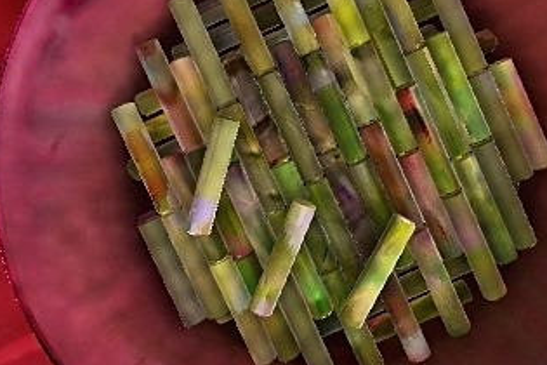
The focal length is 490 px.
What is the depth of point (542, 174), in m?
0.164
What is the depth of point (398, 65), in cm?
15.3
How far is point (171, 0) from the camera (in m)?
0.152
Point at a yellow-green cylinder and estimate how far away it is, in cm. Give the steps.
Position in the image: (202, 209)
Edge pixels: (196, 236), (228, 116)
Size in the image = sqrt((228 - 196)^2 + (236 - 116)^2) = 124 px
Physical size ≈ 3.7 cm
Distance from the camera = focal length * physical size / size in the image = 490 * 3.7 / 124 = 14.6 cm
